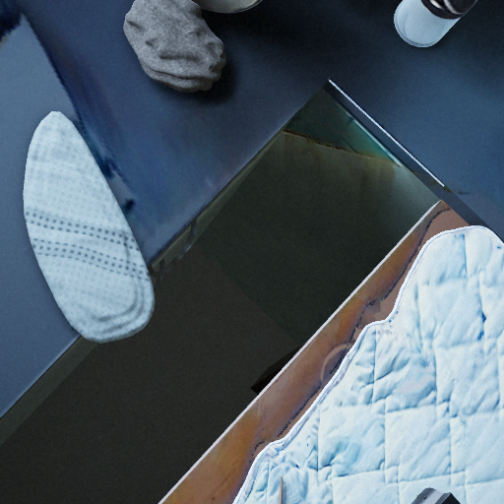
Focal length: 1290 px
Question: the striped cloth at column 83, row 218 broader than 0.73 ft
Write 1 for yes and 0 for no.
Answer: 0

Question: Give me a length estimate for the striped cloth at column 83, row 218.
Answer: 0.8 ft or so.

Question: The crumpled rag at column 178, row 63 to the striped cloth at column 83, row 218, how far?
Answer: roughly 0.7 ft

Question: How far off is the crumpled rag from whoever took this picture?
Answer: Estimated at 4.8 ft.

Question: Give me the depth of the striped cloth at column 83, row 218.
Answer: The striped cloth at column 83, row 218 sits about 4.7 ft away.

